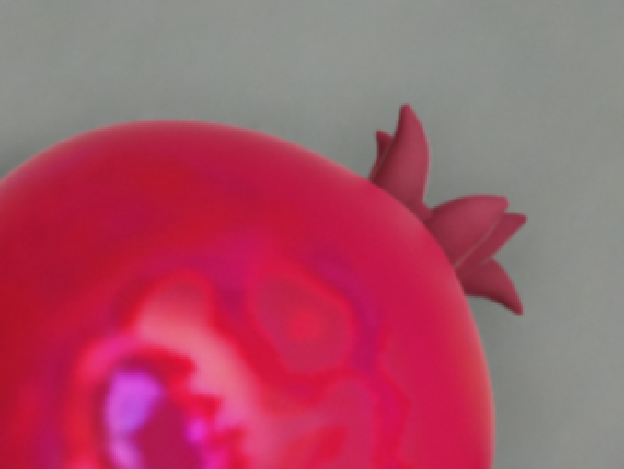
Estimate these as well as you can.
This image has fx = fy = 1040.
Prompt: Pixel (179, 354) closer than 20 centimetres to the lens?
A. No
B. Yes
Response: B

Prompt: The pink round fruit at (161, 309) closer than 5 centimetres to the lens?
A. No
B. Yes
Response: A

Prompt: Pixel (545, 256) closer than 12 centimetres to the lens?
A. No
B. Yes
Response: A

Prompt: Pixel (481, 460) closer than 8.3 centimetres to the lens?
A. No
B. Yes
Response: A

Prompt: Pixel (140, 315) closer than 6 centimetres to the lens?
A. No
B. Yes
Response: A

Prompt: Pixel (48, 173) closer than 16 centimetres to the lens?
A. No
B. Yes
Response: B

